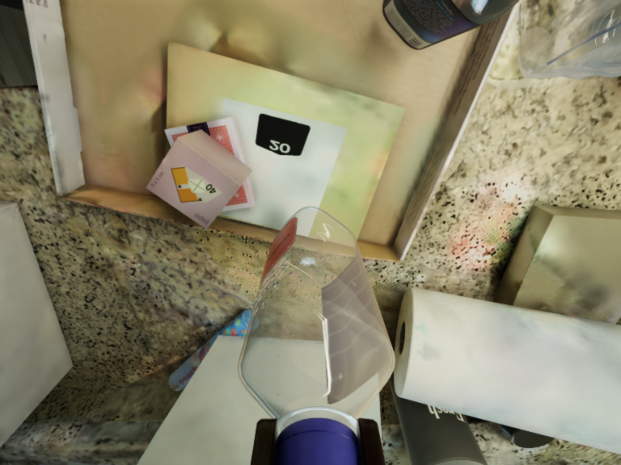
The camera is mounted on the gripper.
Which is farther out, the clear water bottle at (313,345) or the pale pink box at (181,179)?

pale pink box

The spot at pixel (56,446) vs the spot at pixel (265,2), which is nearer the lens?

spot at pixel (265,2)

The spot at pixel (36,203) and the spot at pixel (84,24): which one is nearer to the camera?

spot at pixel (84,24)

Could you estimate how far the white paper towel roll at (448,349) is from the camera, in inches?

11.6

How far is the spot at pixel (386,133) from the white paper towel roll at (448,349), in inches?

9.1

